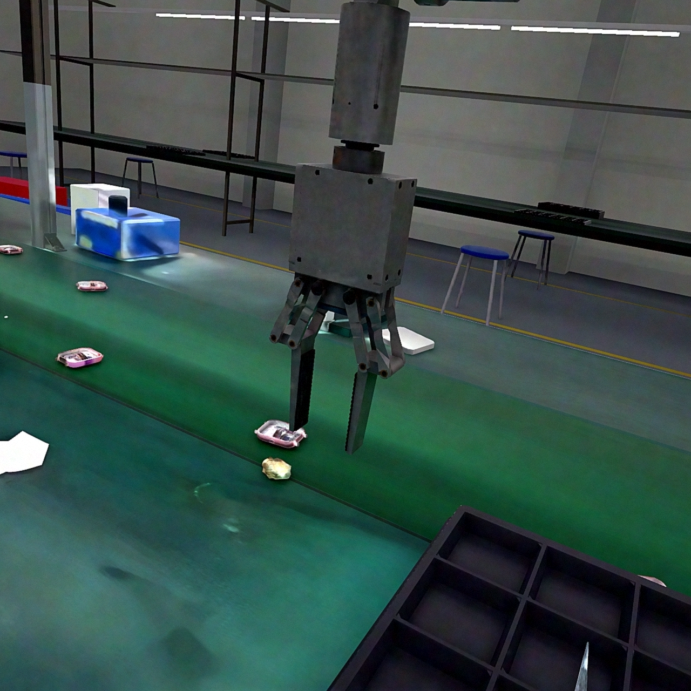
**What's the distance from my viewpoint to the yellowish crumpled wad at (277, 466)?**
0.555 m

**What's the distance from my viewpoint to point (389, 258)?**
0.418 m

**What's the distance from my viewpoint to the white paper scrap at (13, 455)?**
0.532 m

**What's the distance from my viewpoint to the blue box at (92, 229)?**
1.308 m

